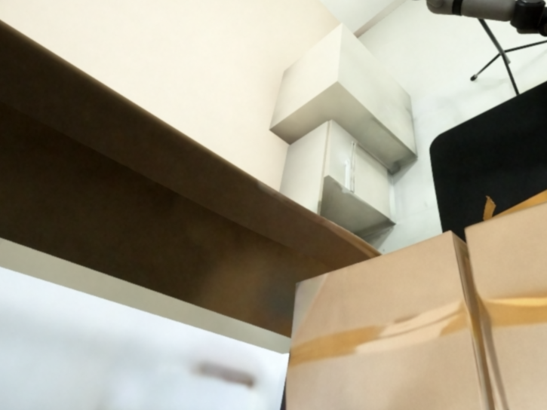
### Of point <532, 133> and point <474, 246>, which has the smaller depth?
point <474, 246>

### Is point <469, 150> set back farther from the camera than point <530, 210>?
yes

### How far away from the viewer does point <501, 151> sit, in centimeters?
about 96.6 centimetres

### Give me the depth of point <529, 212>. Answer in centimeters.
about 51.1 centimetres

